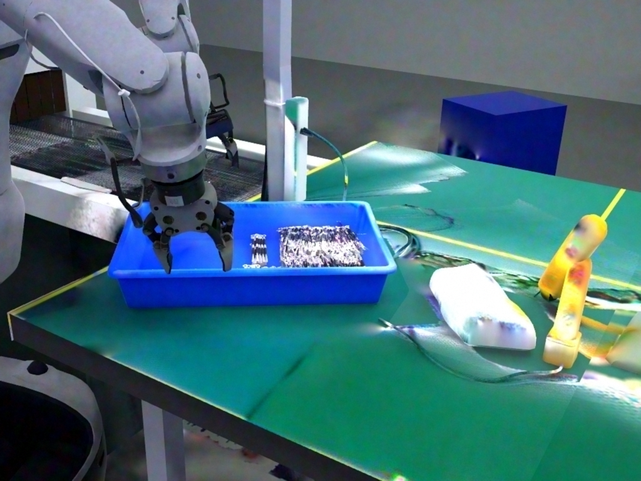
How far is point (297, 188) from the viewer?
4.753 feet

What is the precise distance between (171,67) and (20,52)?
2.080ft

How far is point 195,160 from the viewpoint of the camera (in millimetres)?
794

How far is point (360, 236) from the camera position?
1331 mm

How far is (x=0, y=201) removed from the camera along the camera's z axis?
51.52 inches

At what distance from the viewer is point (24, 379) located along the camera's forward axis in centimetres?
170.6

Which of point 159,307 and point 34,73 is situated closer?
point 159,307

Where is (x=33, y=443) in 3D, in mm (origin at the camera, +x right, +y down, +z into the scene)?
(-687, 485, 1715)

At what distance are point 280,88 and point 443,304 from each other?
1.830 ft

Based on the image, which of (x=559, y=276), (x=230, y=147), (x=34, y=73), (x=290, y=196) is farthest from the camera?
(x=34, y=73)

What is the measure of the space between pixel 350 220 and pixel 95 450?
0.824m

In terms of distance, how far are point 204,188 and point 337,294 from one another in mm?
357

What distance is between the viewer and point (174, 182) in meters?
0.811

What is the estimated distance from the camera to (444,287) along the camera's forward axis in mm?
1110

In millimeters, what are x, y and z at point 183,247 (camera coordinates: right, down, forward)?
(-252, 12, 1311)

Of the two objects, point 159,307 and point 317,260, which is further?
point 317,260

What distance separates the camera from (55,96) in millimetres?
2190
